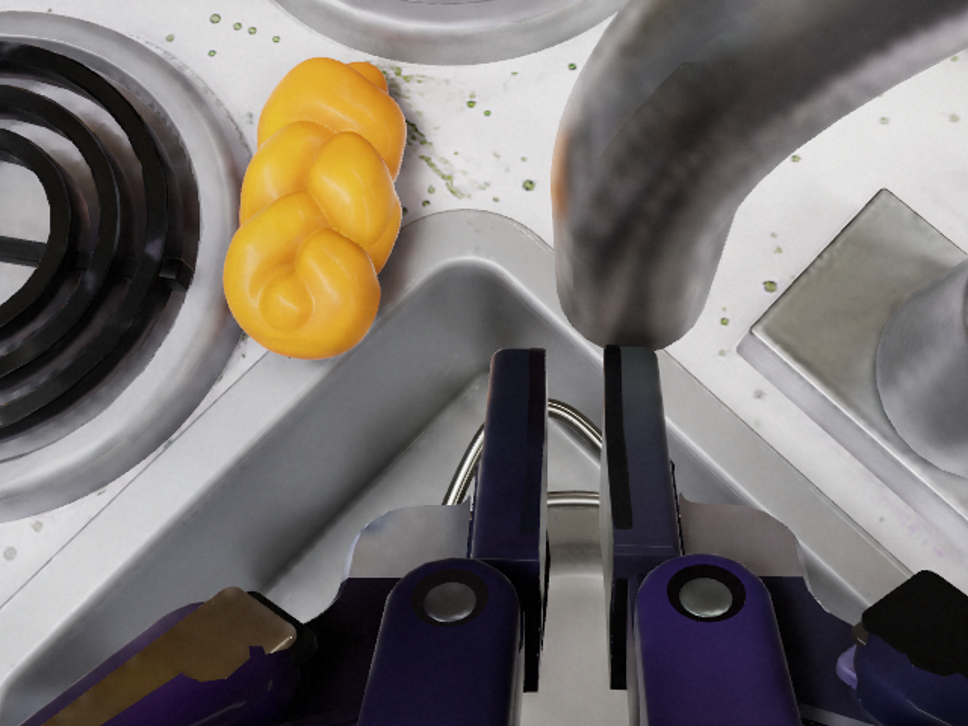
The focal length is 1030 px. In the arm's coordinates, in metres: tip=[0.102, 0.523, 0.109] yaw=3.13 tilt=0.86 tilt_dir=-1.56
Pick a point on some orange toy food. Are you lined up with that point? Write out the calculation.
Orange toy food: at (316, 301)
Spot straight below the gripper: (583, 525)
Error right in the image ≈ -0.060 m
Error up in the image ≈ 0.044 m
Image right, in the arm's axes = (cos(yaw), sin(yaw)) = (cos(3.13), sin(3.13)) = (-1.000, 0.012)
Image up, in the arm's axes = (-sin(yaw), cos(yaw)) = (-0.012, -1.000)
Move = error right * image right + error up * image up = -0.060 * (-1.000, 0.012) + 0.044 * (-0.012, -1.000) = (0.059, -0.045) m
Goal = tip + move = (0.102, 0.523) + (0.059, -0.045) = (0.161, 0.478) m
Length of the move = sqrt(0.059^2 + (-0.045)^2) = 0.074 m
Lined up (within 0.02 m)? 0.074 >= 0.02, so no
